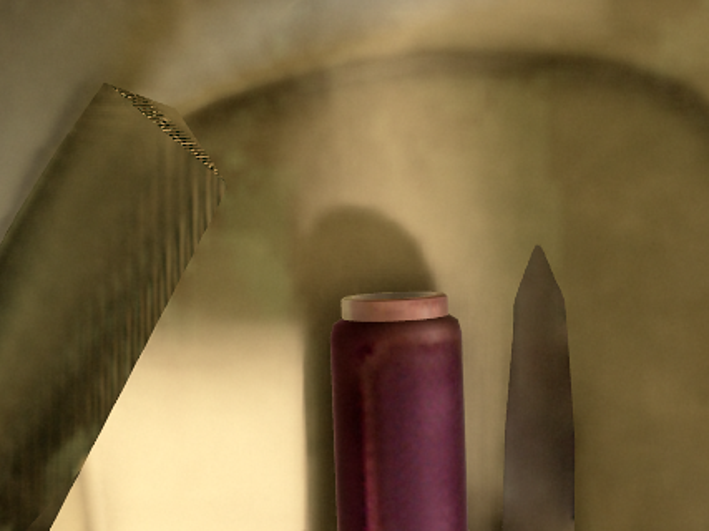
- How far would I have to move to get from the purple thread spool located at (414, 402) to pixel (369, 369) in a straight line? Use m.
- 0.008 meters.
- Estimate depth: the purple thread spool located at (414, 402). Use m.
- 0.135 meters.
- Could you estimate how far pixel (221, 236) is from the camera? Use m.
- 0.155 meters.
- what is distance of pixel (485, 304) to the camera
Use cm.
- 15.3 centimeters.
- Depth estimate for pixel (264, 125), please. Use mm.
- 154 millimeters.
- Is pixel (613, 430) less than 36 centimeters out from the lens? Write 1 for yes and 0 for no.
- 1
